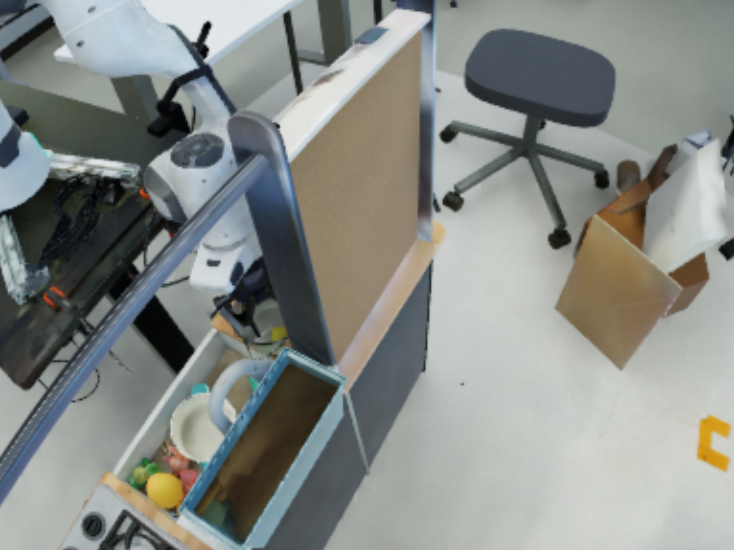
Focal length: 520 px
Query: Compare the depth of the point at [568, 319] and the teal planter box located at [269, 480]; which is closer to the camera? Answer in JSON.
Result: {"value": "teal planter box located at [269, 480]"}
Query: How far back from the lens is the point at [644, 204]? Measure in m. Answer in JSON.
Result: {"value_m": 1.474}
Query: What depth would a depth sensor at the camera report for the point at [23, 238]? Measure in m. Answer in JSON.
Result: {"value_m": 0.892}
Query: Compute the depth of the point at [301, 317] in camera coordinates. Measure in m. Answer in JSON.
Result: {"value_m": 0.661}
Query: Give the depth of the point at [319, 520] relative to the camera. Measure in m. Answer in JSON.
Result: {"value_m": 0.987}
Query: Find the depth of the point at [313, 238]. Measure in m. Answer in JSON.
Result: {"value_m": 0.597}
